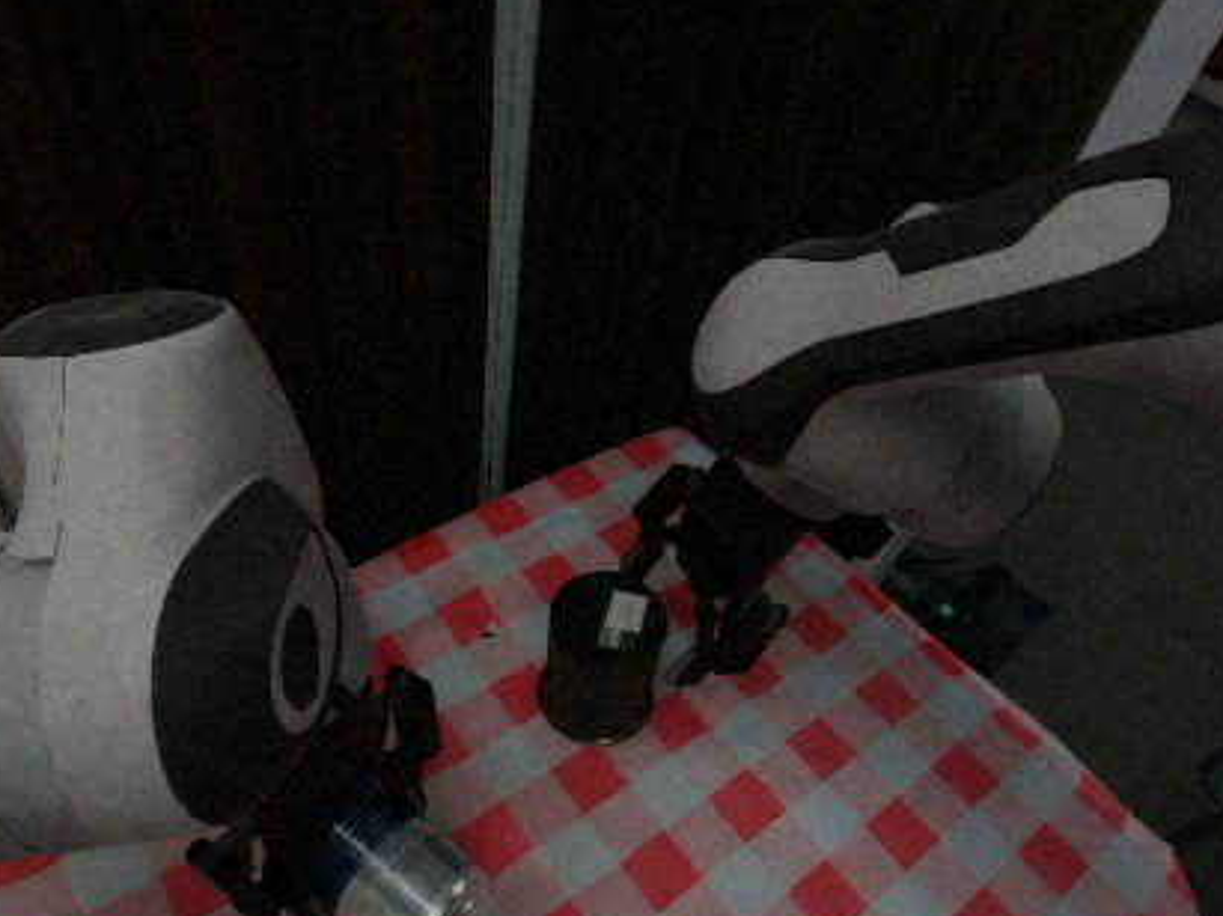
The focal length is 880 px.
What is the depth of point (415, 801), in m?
0.50
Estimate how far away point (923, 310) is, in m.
0.29
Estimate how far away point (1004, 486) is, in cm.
39.4
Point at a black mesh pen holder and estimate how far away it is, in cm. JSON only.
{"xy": [599, 655], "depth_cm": 58.7}
